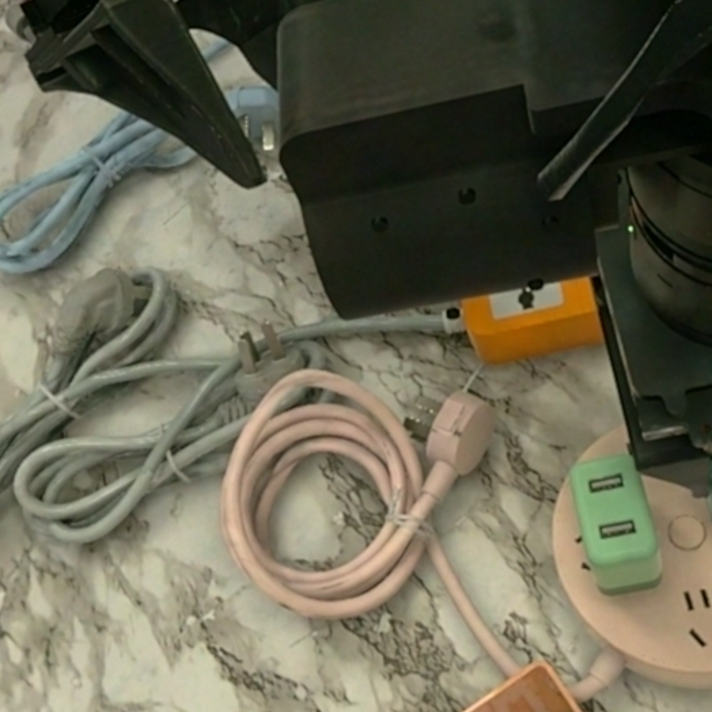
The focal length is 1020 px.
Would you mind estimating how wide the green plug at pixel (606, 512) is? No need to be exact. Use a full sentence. The real-world width of the green plug at pixel (606, 512) is close to 3 cm.
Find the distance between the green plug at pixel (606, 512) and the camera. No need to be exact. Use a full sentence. The camera's distance to the green plug at pixel (606, 512) comes out to 38 cm.
